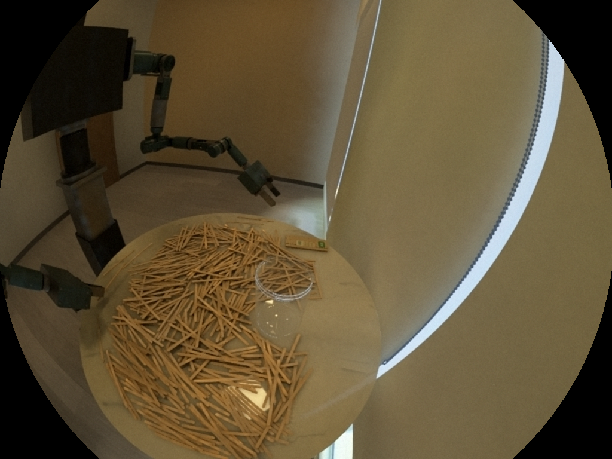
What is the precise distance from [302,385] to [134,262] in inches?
21.83

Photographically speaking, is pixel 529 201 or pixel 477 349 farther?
pixel 477 349

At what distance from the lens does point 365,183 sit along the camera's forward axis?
0.865 metres

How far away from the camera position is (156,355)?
30.2 centimetres

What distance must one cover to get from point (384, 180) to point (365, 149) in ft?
1.249

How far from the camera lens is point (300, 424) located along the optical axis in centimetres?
26.5

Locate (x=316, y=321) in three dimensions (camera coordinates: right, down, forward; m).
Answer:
(0.024, 0.215, 0.466)

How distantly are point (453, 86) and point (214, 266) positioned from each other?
0.707 metres

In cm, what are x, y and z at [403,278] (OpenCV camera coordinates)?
(21.2, 10.7, 42.2)

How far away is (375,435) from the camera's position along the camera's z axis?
0.275m

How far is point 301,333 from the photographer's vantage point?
0.432m

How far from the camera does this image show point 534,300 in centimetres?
10.9

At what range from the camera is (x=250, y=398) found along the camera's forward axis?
291mm

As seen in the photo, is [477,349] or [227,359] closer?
[477,349]

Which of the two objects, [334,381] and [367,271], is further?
[367,271]

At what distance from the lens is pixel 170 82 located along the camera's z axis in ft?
1.866

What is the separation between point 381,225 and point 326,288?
251 mm
